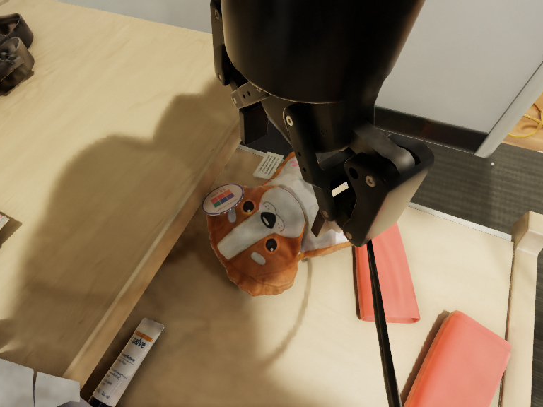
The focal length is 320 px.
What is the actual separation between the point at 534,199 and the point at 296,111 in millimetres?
1329

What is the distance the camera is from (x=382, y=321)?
131mm

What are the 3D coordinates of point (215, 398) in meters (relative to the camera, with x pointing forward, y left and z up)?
(0.239, 0.042, -0.147)

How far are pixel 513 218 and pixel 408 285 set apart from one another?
3.551ft

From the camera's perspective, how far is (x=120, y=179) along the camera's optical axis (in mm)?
259

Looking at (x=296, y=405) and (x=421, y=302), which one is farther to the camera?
(x=421, y=302)

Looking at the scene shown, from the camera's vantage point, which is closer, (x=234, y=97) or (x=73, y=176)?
(x=234, y=97)

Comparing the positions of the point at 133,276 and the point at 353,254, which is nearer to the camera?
the point at 133,276

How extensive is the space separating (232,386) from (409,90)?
116.8 cm

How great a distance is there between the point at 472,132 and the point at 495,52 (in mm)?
300

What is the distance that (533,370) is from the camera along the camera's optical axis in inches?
33.39

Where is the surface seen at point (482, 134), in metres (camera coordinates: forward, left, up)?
(1.161, -0.754, 0.247)

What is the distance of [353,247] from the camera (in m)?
0.30

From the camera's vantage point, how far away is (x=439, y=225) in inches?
12.32

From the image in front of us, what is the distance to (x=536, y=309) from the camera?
3.050 ft

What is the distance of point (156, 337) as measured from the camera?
25.1 cm

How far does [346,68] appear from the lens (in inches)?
4.24

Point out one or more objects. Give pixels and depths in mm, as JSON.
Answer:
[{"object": "red elongated case", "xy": [457, 351], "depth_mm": 234}, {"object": "white tube", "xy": [108, 388], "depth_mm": 228}]
